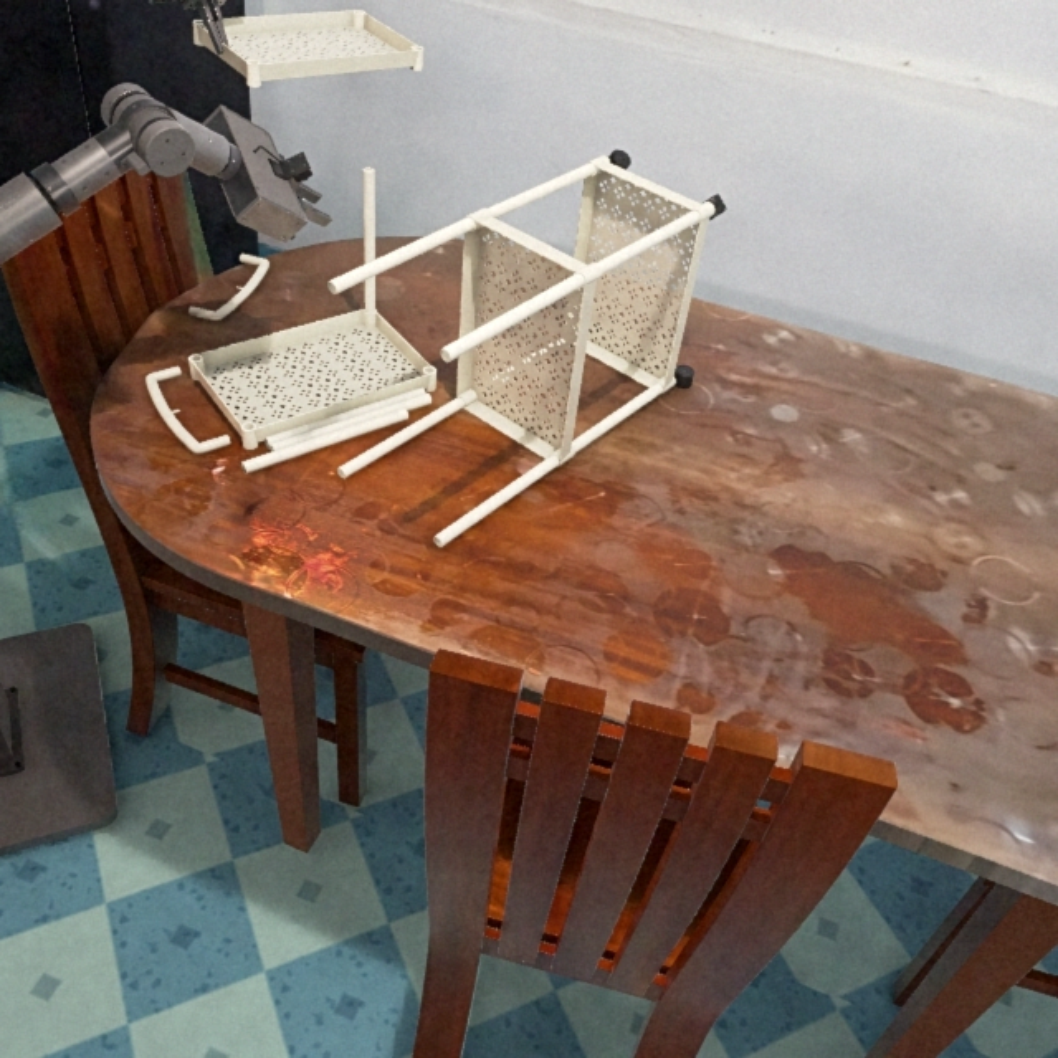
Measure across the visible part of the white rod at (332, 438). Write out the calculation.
True size ≈ 24.6 cm
Edge pixels: (243, 468), (408, 413)
Apparent size = √((408 - 243)² + (468 - 413)²) = 174 px
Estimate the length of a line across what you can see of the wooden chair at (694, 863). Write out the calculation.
True size ≈ 43.6 cm
Edge pixels: (425, 852), (842, 870)
Apparent size = √((842 - 425)² + (870 - 852)²) = 417 px
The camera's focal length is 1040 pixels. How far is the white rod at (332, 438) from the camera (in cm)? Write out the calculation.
Distance = focal length × true size / apparent size = 1040 × 24.6 / 174 = 147.0 cm
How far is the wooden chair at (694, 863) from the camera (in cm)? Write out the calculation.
Distance = focal length × true size / apparent size = 1040 × 43.6 / 417 = 108.7 cm
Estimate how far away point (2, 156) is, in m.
2.213
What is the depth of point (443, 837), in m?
1.074
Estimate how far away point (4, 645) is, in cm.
208.9
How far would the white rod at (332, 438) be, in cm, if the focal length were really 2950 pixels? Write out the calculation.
Distance = focal length × true size / apparent size = 2950 × 24.6 / 174 = 417.1 cm
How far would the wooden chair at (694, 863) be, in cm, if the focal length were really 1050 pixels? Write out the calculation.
Distance = focal length × true size / apparent size = 1050 × 43.6 / 417 = 109.8 cm
